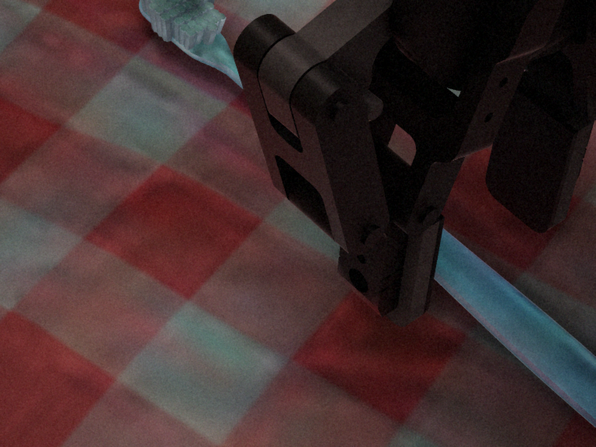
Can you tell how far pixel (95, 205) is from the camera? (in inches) 19
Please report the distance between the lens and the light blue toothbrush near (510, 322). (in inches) 18
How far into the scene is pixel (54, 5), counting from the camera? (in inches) 21
